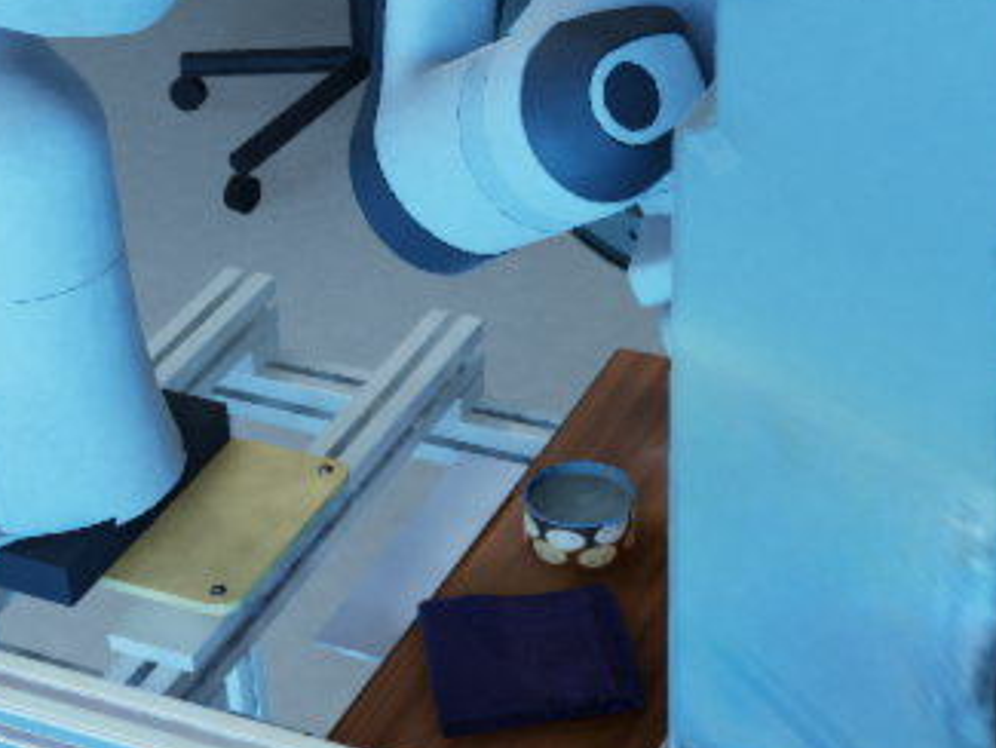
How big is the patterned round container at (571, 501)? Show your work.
Actual span ≈ 6.2 cm
Opposite edges: (524, 515), (634, 515)
Span in pixels = 634 − 524 = 110 px
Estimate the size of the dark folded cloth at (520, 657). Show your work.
Actual span ≈ 11.2 cm
Opposite edges: (429, 670), (631, 642)
Span in pixels = √((631 − 429)² + (670 − 642)²) = 204 px
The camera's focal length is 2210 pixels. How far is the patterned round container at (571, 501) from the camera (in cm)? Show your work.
Depth = focal length × actual span / span in pixels = 2210 × 6.2 / 110 = 124.6 cm
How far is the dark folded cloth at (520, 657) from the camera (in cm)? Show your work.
Depth = focal length × actual span / span in pixels = 2210 × 11.2 / 204 = 121.3 cm
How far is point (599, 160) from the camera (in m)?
0.997
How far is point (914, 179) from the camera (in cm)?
82.9
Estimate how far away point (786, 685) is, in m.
1.005
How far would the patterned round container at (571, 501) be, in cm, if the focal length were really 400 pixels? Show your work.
Depth = focal length × actual span / span in pixels = 400 × 6.2 / 110 = 22.5 cm
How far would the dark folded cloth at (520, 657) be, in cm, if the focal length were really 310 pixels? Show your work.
Depth = focal length × actual span / span in pixels = 310 × 11.2 / 204 = 17.0 cm
